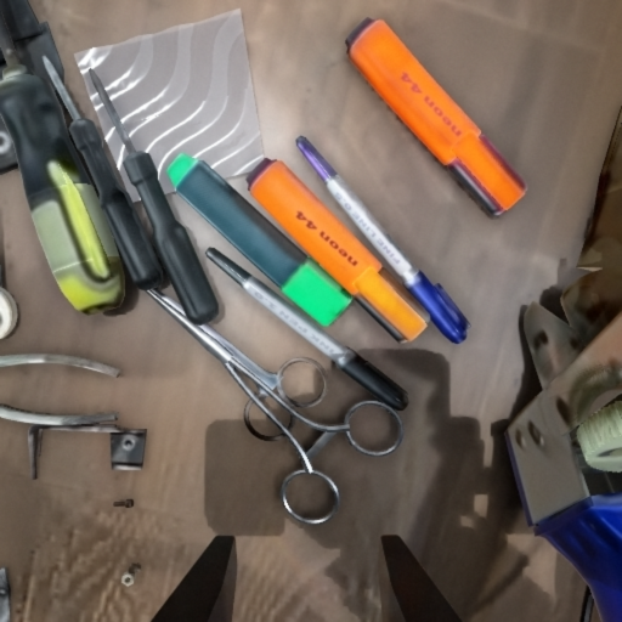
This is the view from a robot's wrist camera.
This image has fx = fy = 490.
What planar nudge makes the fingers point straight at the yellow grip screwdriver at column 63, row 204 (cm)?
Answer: 11.8 centimetres left; 5.2 centimetres up
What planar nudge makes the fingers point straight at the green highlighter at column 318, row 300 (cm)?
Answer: 0.5 centimetres right; 0.1 centimetres up
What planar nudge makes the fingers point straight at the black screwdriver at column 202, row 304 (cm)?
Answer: 5.6 centimetres left; 0.1 centimetres up
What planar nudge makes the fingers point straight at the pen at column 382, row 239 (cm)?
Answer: 3.8 centimetres right; 3.1 centimetres up
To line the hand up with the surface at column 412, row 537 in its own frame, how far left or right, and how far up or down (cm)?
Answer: 6.1 centimetres right; 14.0 centimetres down
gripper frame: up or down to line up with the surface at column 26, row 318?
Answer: down
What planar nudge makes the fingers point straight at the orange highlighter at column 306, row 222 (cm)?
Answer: 0.1 centimetres left; 4.0 centimetres up
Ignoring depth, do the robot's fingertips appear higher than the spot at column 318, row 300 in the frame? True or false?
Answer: false
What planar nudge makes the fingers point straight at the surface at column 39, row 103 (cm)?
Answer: 12.9 centimetres left; 9.7 centimetres up
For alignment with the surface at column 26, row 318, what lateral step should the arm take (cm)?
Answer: 15.7 centimetres left
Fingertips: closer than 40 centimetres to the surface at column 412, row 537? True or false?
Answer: true
